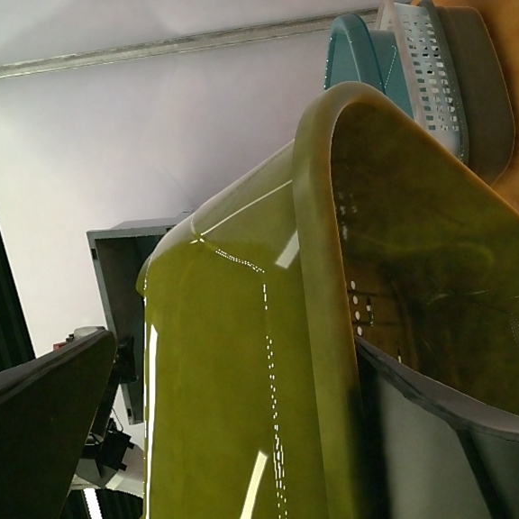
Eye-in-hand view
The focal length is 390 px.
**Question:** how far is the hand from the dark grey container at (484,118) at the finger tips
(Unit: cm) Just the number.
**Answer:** 40.9

